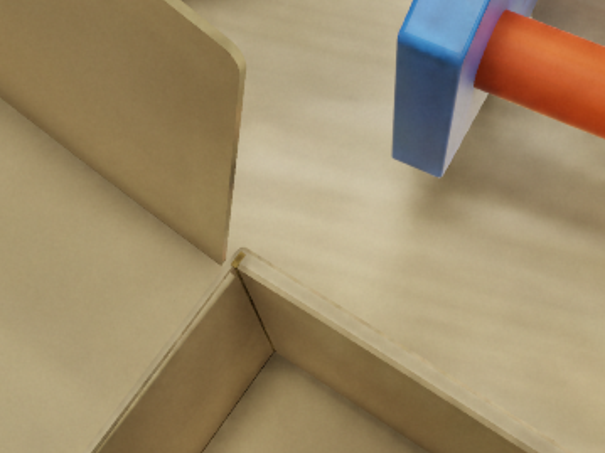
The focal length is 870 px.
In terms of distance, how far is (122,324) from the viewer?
175mm

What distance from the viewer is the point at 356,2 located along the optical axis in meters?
0.288

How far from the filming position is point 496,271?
0.820ft

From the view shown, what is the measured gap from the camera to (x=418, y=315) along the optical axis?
24.7 cm

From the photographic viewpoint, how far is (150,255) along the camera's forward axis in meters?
0.179

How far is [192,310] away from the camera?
0.178 meters

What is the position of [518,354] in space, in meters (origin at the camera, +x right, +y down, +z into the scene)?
(0.060, 0.036, 0.240)

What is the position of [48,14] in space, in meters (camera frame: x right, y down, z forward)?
(-0.040, -0.033, 0.141)

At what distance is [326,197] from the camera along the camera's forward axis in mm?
262

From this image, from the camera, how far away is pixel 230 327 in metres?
0.200

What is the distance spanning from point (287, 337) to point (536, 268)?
8.1 cm

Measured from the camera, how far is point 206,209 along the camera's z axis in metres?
0.164

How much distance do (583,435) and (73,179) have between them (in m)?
0.148

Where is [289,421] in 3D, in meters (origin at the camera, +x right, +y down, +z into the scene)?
(-0.003, 0.053, 0.236)
